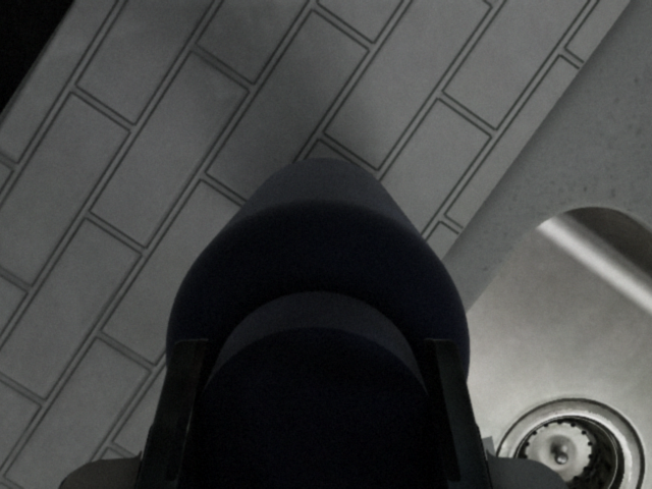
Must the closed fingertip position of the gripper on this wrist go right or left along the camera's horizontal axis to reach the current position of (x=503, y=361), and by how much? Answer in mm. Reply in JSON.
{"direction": "right", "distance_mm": 134}

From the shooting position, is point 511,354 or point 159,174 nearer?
point 159,174

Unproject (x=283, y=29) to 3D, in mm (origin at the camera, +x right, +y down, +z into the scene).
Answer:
(-20, -104, 358)

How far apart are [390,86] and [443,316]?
22.4 cm

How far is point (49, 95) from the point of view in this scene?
0.36 metres

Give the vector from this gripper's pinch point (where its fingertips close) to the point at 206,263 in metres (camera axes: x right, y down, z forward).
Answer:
(-0.025, -0.021, 0.018)

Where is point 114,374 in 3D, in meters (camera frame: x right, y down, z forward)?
(-0.111, 0.068, 0.389)

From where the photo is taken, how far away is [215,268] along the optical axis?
0.525 ft

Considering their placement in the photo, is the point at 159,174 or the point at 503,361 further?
the point at 503,361

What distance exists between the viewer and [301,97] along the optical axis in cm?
36.4

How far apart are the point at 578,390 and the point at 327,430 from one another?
0.48 meters

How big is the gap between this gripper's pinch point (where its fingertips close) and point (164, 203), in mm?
244

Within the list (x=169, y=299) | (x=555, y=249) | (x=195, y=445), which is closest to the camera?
(x=195, y=445)

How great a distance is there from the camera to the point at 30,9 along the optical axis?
1202mm

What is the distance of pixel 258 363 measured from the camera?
0.12 m

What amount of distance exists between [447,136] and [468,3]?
0.06 meters

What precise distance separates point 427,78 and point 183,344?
259 mm

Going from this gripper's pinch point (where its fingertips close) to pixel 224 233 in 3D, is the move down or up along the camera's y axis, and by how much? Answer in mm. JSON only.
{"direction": "up", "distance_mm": 28}

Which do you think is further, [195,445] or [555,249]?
[555,249]

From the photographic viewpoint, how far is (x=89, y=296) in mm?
381

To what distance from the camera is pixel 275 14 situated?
357 millimetres

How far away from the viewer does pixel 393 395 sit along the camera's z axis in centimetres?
12.4

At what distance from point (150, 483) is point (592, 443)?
557 mm

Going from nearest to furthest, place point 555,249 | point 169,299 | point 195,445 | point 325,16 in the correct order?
point 195,445
point 325,16
point 169,299
point 555,249

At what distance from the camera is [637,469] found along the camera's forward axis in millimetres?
574

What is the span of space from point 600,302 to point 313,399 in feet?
1.54

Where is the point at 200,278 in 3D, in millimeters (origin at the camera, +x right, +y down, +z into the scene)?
(-27, 7, 162)
